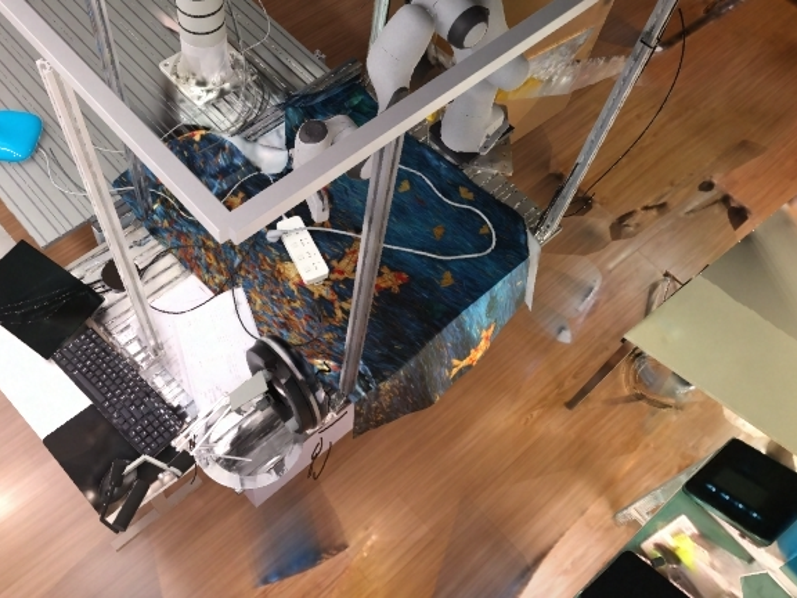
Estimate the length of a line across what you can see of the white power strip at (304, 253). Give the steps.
Real size: about 16.8 cm
Edges: (293, 232), (320, 283)
Size in pixels = sqrt((320 - 293)^2 + (283 - 232)^2) = 58 px
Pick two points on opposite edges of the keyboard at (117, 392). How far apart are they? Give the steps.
Real size: about 12.9 cm
Edges: (99, 410), (138, 373)
Size in pixels = sqrt((138 - 99)^2 + (410 - 373)^2) = 54 px
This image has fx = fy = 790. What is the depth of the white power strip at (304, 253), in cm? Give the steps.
Depth = focal length * real size / size in pixels = 790 * 16.8 / 58 = 228.8 cm
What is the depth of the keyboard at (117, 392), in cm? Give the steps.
Depth = focal length * real size / size in pixels = 790 * 12.9 / 54 = 188.7 cm
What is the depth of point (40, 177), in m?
2.197
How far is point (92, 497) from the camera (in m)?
1.863
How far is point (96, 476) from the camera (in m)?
1.887
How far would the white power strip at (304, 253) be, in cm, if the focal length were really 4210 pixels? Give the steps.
Depth = focal length * real size / size in pixels = 4210 * 16.8 / 58 = 1219.4 cm
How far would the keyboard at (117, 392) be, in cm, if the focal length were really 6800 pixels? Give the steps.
Depth = focal length * real size / size in pixels = 6800 * 12.9 / 54 = 1624.4 cm
